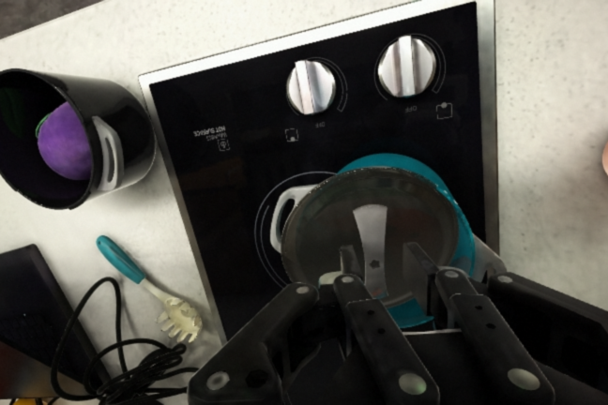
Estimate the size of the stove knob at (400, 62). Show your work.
Physical span ≈ 4.1 cm
Edge pixels: (387, 48), (426, 88)
Apparent span = √((426 - 387)² + (88 - 48)²) = 56 px
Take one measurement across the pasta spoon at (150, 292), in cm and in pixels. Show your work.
Physical span ≈ 16.6 cm
Edge pixels: (96, 238), (195, 337)
Apparent span = √((195 - 96)² + (337 - 238)²) = 140 px
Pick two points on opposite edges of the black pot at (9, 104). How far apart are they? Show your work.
Physical span ≈ 11.7 cm
Edge pixels: (46, 208), (62, 73)
Apparent span = √((62 - 46)² + (208 - 73)²) = 136 px
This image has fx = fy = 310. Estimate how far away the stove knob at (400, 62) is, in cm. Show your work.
Depth = focal length × physical span / apparent span = 310 × 4.1 / 56 = 22.7 cm
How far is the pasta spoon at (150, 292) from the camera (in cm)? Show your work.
Depth = focal length × physical span / apparent span = 310 × 16.6 / 140 = 36.8 cm
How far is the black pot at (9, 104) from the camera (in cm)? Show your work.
Depth = focal length × physical span / apparent span = 310 × 11.7 / 136 = 26.7 cm
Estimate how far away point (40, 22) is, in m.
1.318
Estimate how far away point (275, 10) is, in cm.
25.3
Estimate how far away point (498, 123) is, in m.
0.237
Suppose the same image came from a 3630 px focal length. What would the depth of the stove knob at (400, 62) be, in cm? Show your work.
Depth = focal length × physical span / apparent span = 3630 × 4.1 / 56 = 265.8 cm
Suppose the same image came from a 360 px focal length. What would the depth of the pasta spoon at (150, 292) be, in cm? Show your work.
Depth = focal length × physical span / apparent span = 360 × 16.6 / 140 = 42.7 cm
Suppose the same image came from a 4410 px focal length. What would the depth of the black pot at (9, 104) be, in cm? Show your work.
Depth = focal length × physical span / apparent span = 4410 × 11.7 / 136 = 379.4 cm
